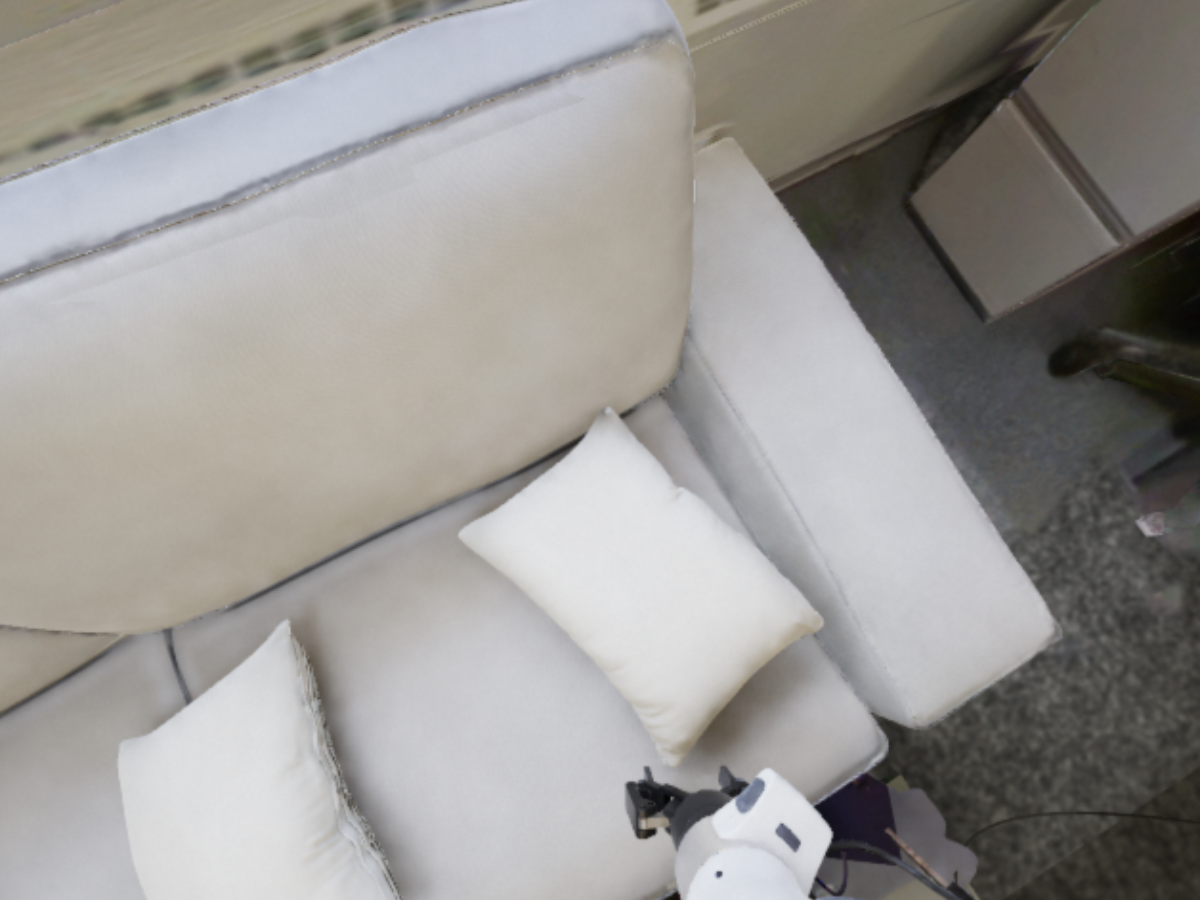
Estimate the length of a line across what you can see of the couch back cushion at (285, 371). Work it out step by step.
Actual size ≈ 46.0 cm
Opposite edges: (193, 114), (348, 544)
Size in pixels = √((348 − 193)² + (544 − 114)²) = 457 px
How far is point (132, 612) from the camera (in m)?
0.57
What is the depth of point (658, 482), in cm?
60.4
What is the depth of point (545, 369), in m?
0.55
